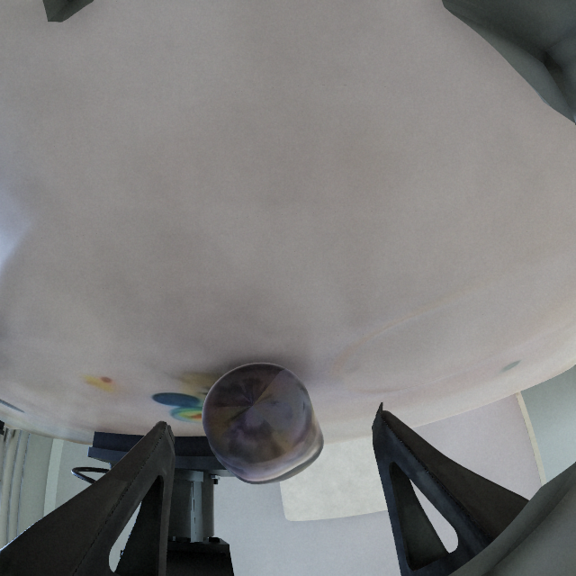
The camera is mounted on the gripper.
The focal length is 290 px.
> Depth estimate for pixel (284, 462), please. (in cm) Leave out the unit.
7.9
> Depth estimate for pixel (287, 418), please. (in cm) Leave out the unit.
8.1
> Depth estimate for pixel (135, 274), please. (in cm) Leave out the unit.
6.4
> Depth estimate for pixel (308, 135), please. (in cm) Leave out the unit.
4.2
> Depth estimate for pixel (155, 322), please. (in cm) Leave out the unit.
7.9
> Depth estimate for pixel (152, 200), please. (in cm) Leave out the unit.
4.9
